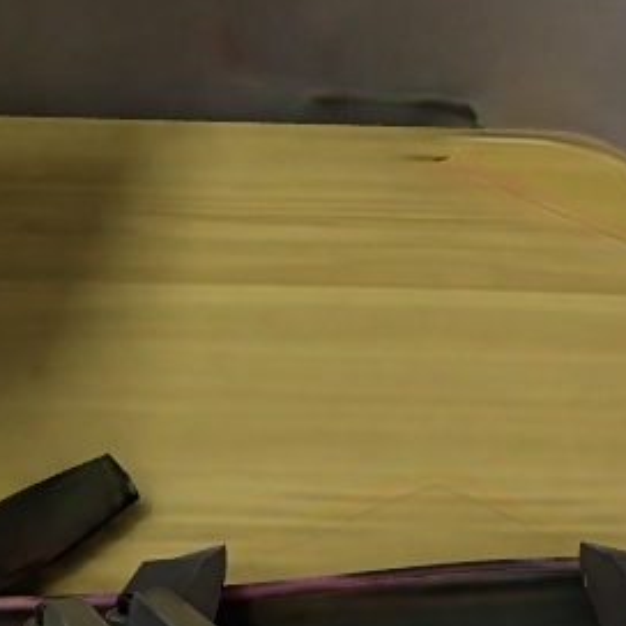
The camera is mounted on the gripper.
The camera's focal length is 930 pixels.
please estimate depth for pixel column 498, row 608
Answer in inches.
~8.4 inches.
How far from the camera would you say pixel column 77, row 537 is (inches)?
~9.5 inches.
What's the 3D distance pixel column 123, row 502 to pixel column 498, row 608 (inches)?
~4.1 inches.
